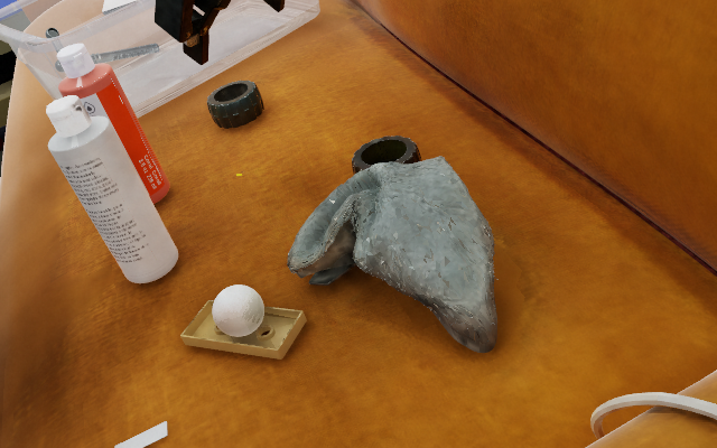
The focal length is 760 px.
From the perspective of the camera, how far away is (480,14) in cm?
65.9

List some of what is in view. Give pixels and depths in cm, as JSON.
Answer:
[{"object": "white bottle", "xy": [106, 186], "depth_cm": 58.5}, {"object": "white ball", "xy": [234, 318], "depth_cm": 52.9}, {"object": "black ring", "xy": [226, 104], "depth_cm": 82.0}, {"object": "white cable", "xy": [632, 400], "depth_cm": 30.4}]

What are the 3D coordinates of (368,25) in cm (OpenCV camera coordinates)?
(1.3, -26.9, 102.0)

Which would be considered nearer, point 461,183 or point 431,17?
point 461,183

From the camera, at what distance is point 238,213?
2.294 feet

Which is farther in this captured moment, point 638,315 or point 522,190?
point 522,190

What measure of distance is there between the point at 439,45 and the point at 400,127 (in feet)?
0.303

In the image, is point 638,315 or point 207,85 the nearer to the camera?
point 638,315

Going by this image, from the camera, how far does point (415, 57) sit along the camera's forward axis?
35.50 inches

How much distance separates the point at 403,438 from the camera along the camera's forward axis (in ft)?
1.466

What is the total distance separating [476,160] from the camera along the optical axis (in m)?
0.674

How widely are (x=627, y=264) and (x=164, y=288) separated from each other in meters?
0.368

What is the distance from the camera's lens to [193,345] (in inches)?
22.06

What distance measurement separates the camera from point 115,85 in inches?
27.15

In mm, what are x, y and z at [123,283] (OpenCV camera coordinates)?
(-204, 52, 656)

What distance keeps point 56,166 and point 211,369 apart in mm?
474

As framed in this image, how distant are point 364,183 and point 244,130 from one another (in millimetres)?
301

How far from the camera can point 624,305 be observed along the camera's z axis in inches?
19.28
